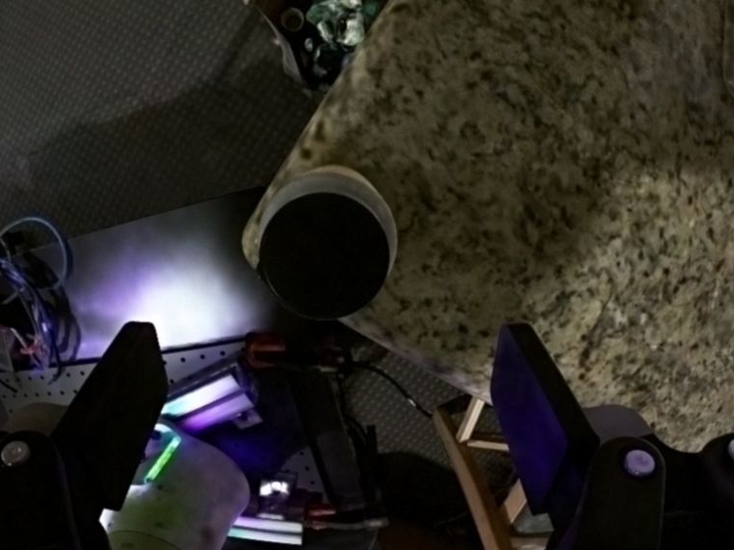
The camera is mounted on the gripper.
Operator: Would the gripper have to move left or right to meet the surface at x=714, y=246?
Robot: The answer is right.
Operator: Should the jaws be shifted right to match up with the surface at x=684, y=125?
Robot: yes
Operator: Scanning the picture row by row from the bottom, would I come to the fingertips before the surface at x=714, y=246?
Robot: Yes.
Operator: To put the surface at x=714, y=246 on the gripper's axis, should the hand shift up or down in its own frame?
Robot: Go down.
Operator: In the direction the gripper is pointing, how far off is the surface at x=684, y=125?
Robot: Estimated 14.7 cm.
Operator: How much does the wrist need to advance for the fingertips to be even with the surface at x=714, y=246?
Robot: 13.1 cm forward.
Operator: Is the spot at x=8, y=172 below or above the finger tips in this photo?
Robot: The spot at x=8, y=172 appears above the finger tips in the photo.
